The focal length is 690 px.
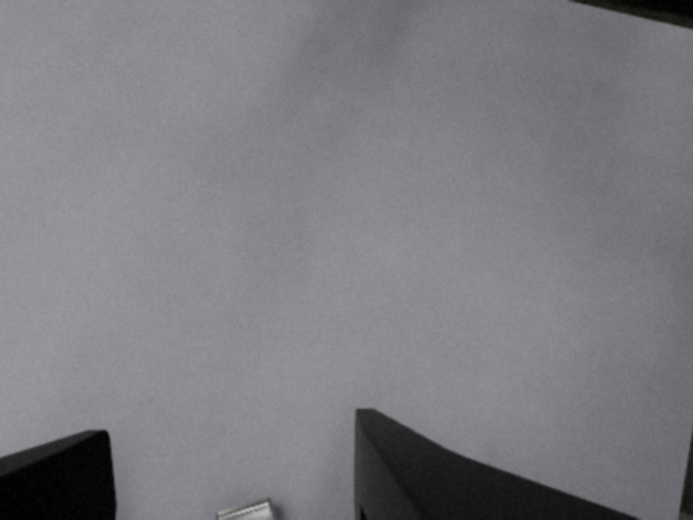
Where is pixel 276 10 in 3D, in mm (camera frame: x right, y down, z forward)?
(-26, -91, 253)

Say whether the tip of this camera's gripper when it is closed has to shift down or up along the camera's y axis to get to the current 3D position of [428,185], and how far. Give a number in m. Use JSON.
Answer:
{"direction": "up", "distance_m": 0.051}

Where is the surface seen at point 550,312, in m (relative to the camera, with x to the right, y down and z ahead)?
(0.055, 0.014, 0.188)

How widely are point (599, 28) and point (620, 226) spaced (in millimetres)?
84

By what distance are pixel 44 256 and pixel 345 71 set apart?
11.5cm

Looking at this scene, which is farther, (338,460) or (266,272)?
(266,272)

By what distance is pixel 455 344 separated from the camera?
0.183 meters

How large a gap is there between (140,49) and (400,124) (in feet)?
0.319

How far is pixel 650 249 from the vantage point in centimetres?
19.8

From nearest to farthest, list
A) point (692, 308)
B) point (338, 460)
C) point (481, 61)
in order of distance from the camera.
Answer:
point (338, 460), point (692, 308), point (481, 61)

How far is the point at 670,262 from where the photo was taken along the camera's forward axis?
196 millimetres

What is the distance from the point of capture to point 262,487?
163 millimetres

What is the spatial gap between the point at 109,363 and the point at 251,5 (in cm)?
14.5

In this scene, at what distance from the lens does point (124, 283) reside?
19.3 cm

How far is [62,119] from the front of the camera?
22.5cm

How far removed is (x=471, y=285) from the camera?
192 millimetres

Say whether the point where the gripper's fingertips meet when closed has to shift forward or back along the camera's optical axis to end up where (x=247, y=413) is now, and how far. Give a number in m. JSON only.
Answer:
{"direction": "forward", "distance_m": 0.075}

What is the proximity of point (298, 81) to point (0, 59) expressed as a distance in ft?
0.349

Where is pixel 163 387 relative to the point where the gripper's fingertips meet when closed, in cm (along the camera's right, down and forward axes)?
(-3.1, 0.4, 7.9)

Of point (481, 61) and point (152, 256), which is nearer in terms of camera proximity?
point (152, 256)

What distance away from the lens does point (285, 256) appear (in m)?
0.197

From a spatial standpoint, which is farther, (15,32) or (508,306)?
(15,32)

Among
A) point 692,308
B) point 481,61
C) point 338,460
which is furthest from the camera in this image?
point 481,61

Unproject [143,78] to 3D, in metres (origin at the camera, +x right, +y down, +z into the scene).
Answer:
(-0.070, -0.062, 0.235)

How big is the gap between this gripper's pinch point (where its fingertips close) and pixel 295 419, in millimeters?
75

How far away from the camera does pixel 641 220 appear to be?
203 millimetres
